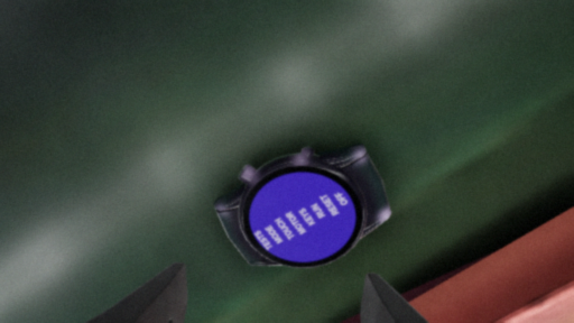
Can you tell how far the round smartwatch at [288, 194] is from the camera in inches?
5.5 inches
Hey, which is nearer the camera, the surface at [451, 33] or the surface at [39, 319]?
the surface at [451, 33]
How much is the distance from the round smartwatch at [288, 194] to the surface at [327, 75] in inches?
1.5 inches
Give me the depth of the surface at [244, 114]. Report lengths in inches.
5.5 inches
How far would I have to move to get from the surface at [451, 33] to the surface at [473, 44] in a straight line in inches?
0.3 inches
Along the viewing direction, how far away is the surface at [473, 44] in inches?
5.0 inches
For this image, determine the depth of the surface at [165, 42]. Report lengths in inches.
5.1 inches
